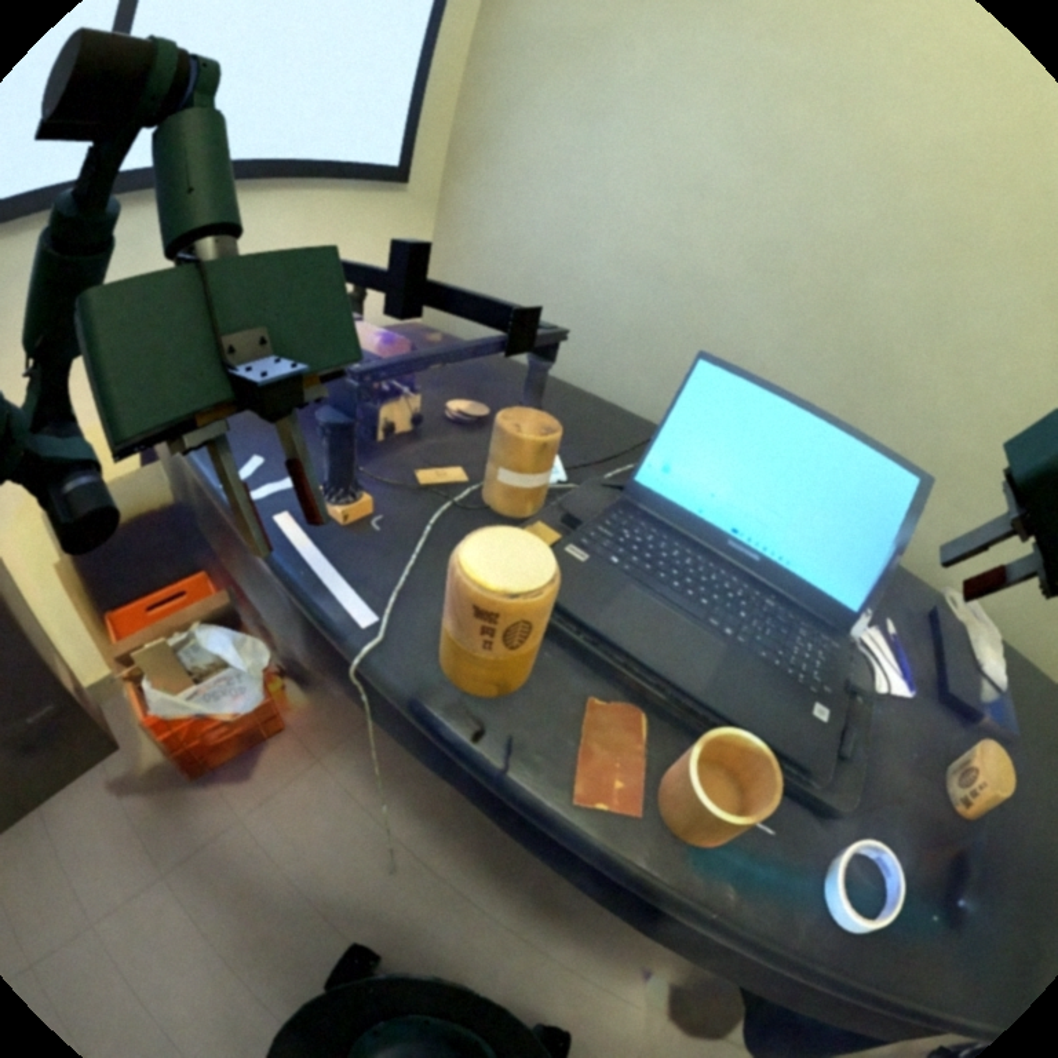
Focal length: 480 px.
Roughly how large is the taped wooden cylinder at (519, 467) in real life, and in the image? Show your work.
Physical size: about 14.0 cm
Opposite edges: (510, 516), (531, 409)
Apparent size = sqrt((531 - 510)^2 + (516 - 409)^2) = 109 px
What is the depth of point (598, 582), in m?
0.500
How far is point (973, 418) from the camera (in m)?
0.586
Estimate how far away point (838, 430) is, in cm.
52.8
